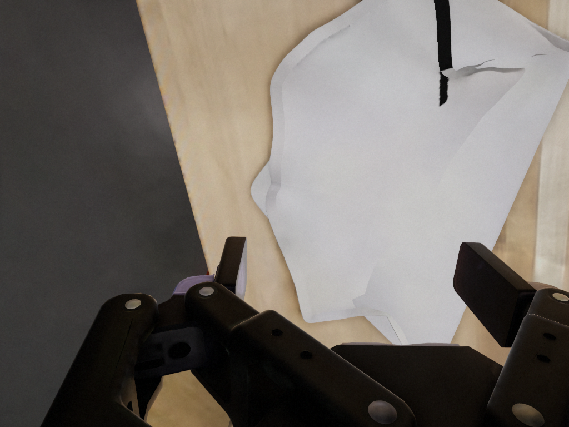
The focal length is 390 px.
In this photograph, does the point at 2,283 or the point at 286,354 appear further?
the point at 2,283

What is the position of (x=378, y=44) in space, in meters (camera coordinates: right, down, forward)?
(0.072, -0.130, 0.298)

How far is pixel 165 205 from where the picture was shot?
1444mm

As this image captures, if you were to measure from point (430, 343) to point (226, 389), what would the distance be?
54 mm

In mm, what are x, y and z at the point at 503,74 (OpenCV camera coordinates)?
(169, -107, 298)

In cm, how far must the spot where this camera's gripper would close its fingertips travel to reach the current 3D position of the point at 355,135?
17.7

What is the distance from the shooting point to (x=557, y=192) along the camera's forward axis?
0.335 metres

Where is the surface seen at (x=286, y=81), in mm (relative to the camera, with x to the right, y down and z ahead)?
(2, -107, 313)

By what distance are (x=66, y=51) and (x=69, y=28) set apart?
76 millimetres

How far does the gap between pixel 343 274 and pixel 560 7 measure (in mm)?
271

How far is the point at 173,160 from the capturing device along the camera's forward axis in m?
1.384

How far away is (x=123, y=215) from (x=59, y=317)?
583 mm

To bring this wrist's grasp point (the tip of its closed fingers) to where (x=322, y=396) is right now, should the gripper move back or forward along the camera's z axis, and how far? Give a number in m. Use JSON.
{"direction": "back", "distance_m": 0.097}

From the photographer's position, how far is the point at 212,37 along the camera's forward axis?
30.9 centimetres

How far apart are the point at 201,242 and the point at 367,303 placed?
6.80 inches

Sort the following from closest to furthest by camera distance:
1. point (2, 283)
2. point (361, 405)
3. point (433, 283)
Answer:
point (361, 405), point (433, 283), point (2, 283)

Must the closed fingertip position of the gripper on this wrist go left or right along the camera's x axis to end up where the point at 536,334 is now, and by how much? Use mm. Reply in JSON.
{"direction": "right", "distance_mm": 30}

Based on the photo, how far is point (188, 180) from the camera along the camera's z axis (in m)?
0.352

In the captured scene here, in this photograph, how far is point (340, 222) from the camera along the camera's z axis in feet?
1.144

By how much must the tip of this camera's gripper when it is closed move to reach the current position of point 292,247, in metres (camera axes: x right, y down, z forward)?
(-0.020, 0.018, 0.197)

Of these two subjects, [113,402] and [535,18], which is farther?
[535,18]

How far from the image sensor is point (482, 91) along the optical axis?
30.4 cm

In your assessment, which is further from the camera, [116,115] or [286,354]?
[116,115]

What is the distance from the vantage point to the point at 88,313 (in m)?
1.632

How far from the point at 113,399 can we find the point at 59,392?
0.011 meters

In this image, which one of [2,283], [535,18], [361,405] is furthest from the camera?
[2,283]

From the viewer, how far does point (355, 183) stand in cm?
33.4
